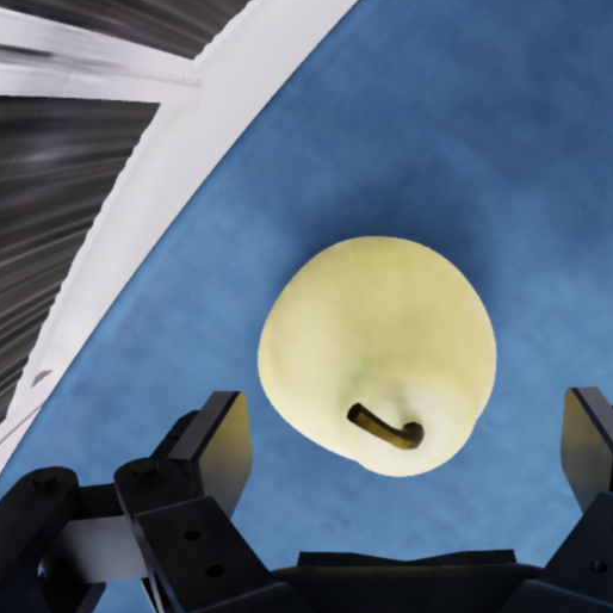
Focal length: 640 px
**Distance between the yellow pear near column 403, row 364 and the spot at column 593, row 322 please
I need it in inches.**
4.6 inches

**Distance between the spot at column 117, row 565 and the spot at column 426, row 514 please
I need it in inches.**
6.7 inches

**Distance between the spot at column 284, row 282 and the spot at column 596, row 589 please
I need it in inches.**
6.9 inches

